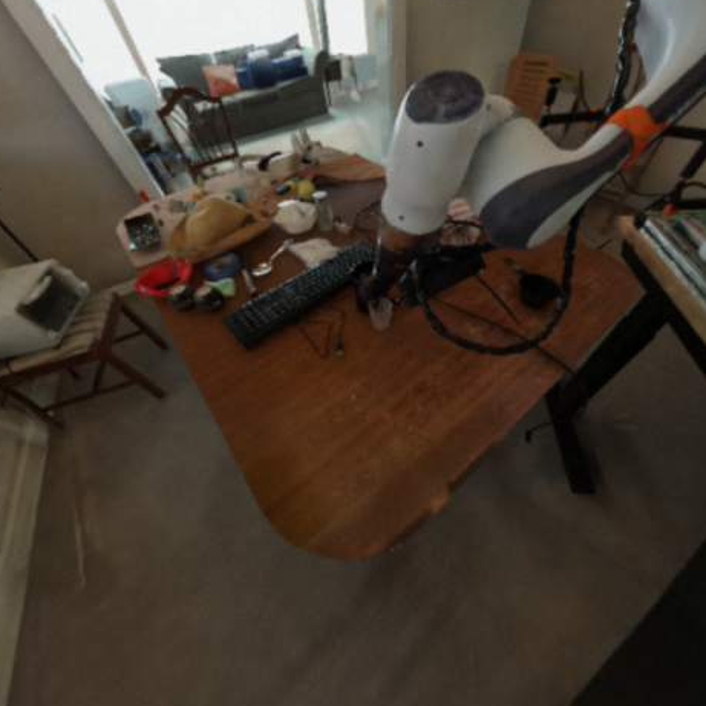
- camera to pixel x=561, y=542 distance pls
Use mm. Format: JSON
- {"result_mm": 998}
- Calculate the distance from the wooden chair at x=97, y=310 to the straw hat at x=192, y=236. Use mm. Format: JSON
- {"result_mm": 932}
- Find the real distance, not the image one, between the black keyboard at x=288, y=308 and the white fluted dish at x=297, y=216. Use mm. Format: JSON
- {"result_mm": 467}
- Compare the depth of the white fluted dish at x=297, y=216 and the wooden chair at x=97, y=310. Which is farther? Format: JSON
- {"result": "wooden chair"}
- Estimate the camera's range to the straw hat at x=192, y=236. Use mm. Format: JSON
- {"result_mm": 849}
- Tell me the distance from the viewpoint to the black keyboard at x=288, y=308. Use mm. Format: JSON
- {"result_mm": 698}
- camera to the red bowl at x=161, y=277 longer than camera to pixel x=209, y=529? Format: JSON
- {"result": false}
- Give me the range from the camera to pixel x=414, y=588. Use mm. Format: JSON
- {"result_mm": 996}
